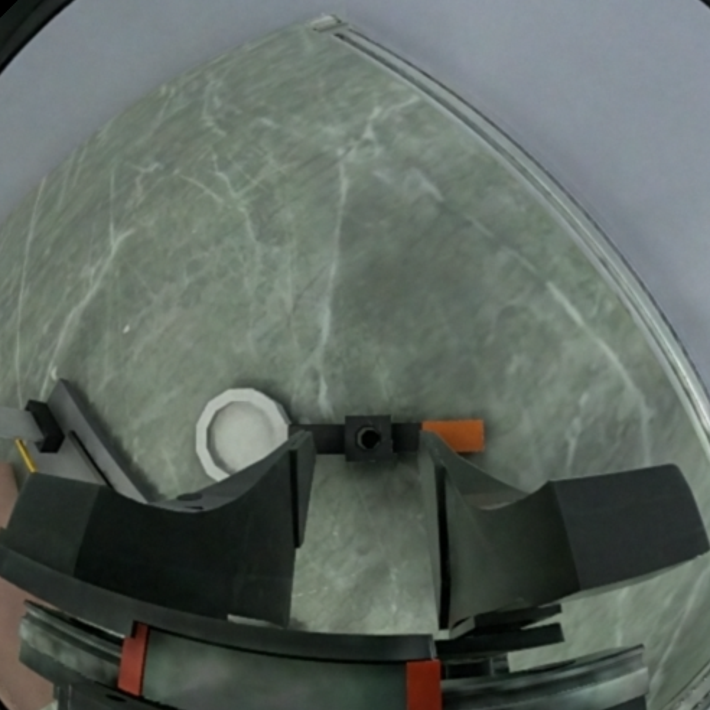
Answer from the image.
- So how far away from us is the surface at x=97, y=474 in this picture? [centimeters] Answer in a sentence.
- That's 16.5 centimetres.
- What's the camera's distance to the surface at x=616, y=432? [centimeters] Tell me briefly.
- About 15.9 centimetres from the camera.
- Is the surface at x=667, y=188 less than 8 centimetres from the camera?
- No.
